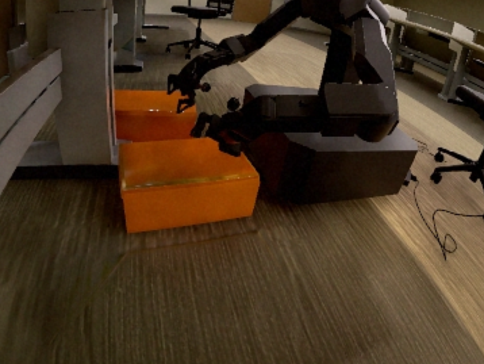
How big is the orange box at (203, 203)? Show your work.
Real size: about 39.3 cm
Endpoints: (124, 213), (255, 198)
Size in the image = sqrt((255 - 124)^2 + (213 - 198)^2) = 132 px
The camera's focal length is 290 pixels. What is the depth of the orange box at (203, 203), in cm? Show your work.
Depth = focal length * real size / size in the image = 290 * 39.3 / 132 = 86.3 cm
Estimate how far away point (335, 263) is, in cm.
78.7
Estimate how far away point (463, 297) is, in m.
0.644
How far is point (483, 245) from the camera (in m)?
0.841
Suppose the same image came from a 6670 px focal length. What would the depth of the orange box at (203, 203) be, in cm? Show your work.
Depth = focal length * real size / size in the image = 6670 * 39.3 / 132 = 1985.8 cm
